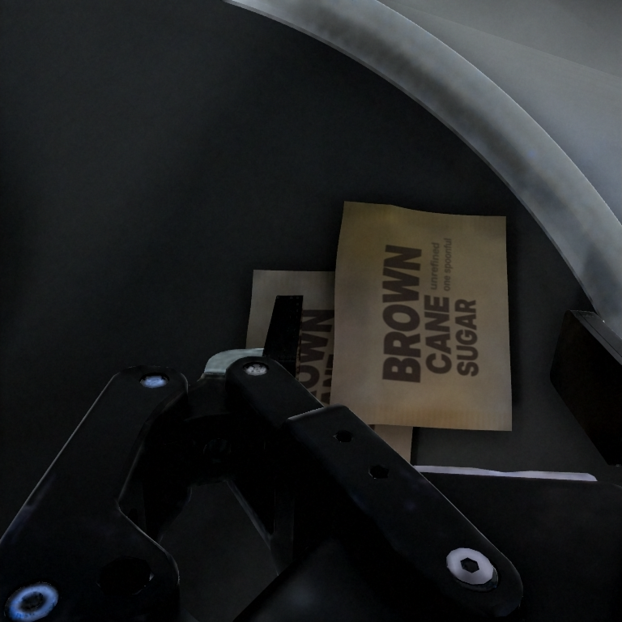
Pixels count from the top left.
Is the arm lined up on pixel 240,311, give or take 0.024 m? (Y/N) Answer: N
With 0.01 m more along my pointing direction, would I still be short of pixel 149,270? (Y/N) Answer: Y
If you want to line up with pixel 149,270, is it a left or a right move? Answer: Left
How close are the fingertips to the sugar packet located at 409,308, distance-wise? Use metres. Answer: 0.008 m
pixel 504,283 less than 0.019 m from the end effector fingertips
(Y/N) Answer: N
Along the direction of approach, how far does pixel 240,311 lie ahead of the tips? Use metres. Answer: 0.019 m
How far is pixel 149,270 from the tool's pointing line, up or down, in the wrist camera image? Use metres. Answer: 0.006 m up
